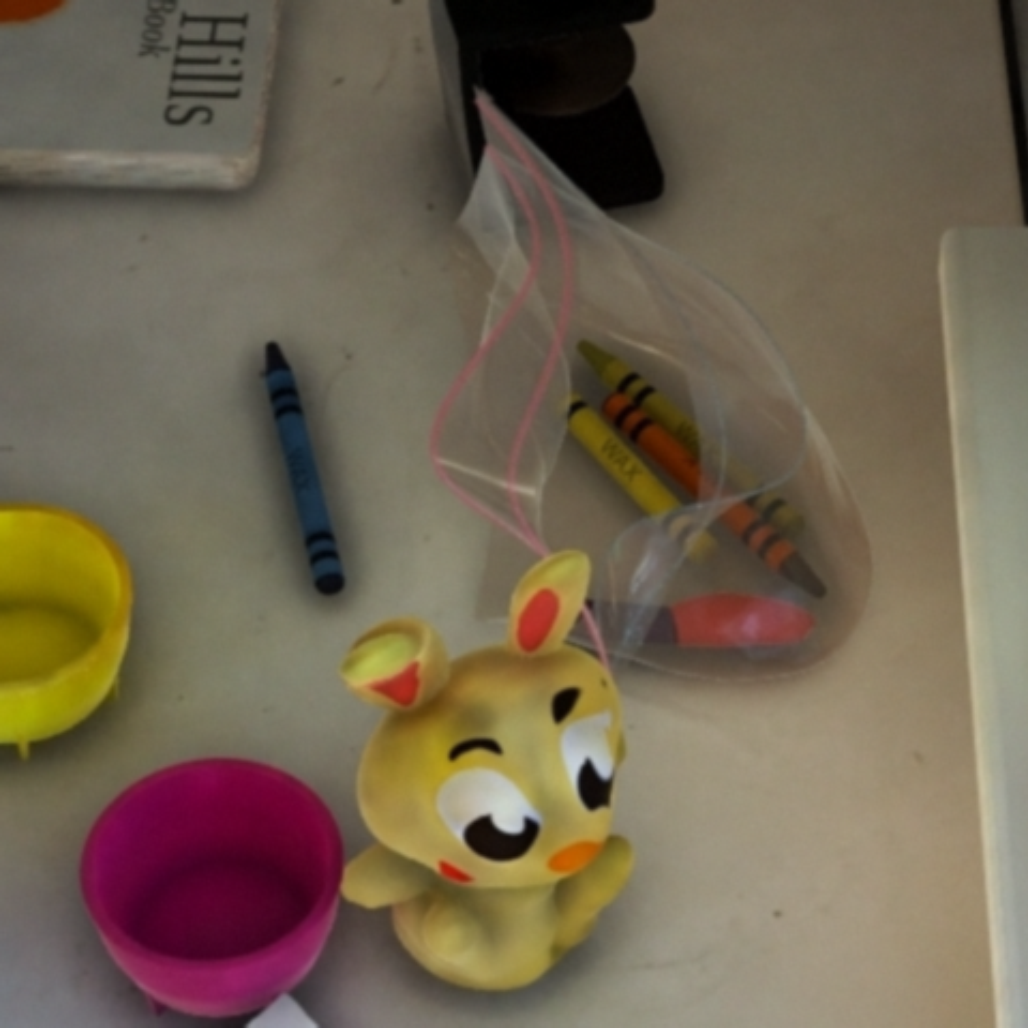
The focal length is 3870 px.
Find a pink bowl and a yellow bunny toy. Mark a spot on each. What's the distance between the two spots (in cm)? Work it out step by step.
Pink bowl: pixel (178, 913), depth ≈ 90.1 cm
Yellow bunny toy: pixel (457, 829), depth ≈ 83.1 cm
Offset across the image ≈ 7.3 cm
Depth offset = 90.1 − 83.1 = 7.0 cm
Straight-line distance = √(offset across the image² + depth offset²) = √(7.3² + 7.0²) = 10.1 cm
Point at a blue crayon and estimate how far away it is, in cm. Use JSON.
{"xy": [296, 446], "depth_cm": 99.5}
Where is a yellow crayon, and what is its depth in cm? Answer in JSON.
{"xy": [649, 497], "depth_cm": 98.6}
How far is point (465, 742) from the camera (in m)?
0.82
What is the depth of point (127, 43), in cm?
108.3
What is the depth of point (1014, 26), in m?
1.20
